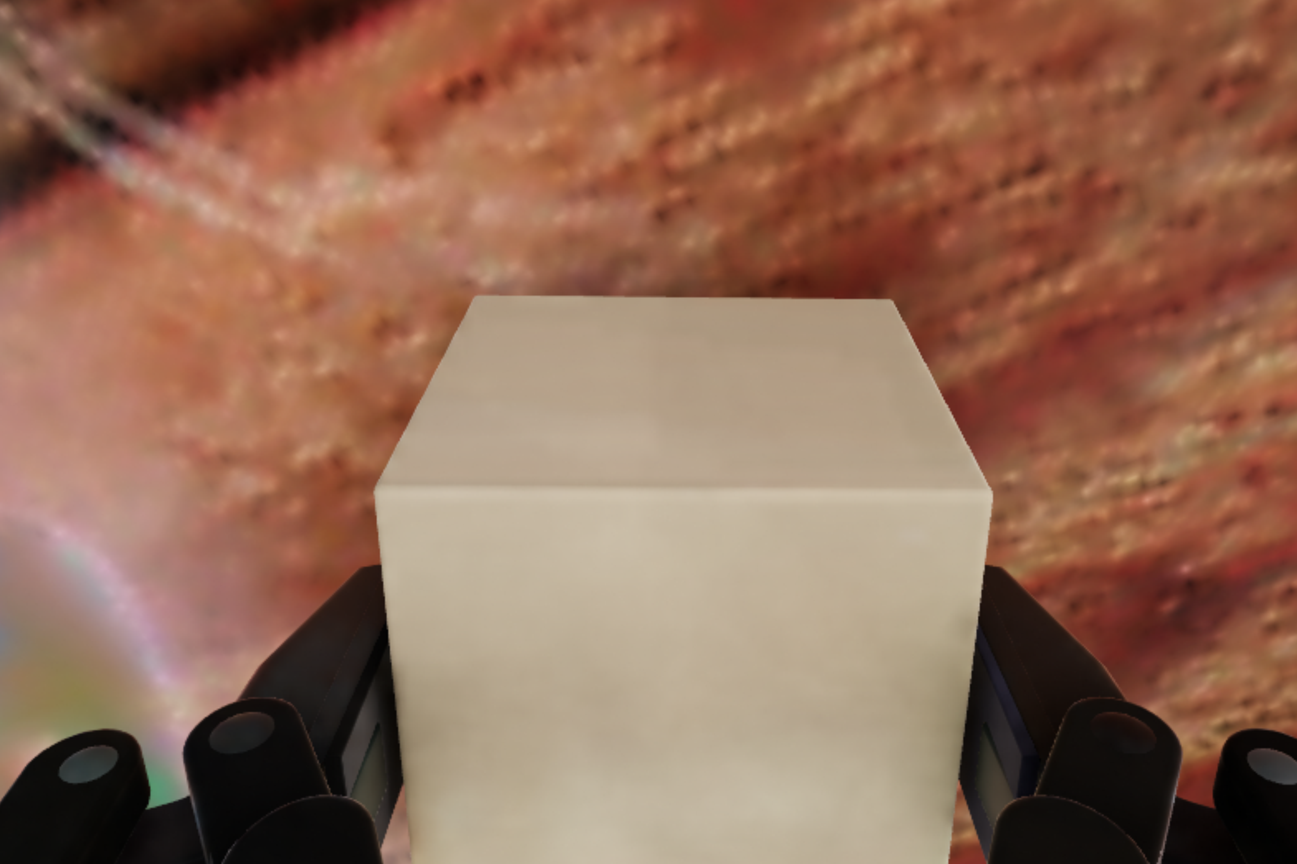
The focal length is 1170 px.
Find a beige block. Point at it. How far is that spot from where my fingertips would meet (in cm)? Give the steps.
Where the fingertips would meet: at (679, 597), depth ≈ 15.2 cm
Beige block: at (582, 555), depth ≈ 11.4 cm
Ahead = object depth - fingertip depth = 11.4 - 15.2 = -3.8 cm
Right of the fingertips ≈ -1.0 cm
Down from the fingertips ≈ -1.1 cm
Distance = √(ahead² + right² + down²) = √((-3.8)² + (-1.0)² + (-1.1)²) = 4.1 cm
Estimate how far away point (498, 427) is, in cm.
12.4
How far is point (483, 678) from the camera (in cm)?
12.0
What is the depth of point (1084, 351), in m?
0.198
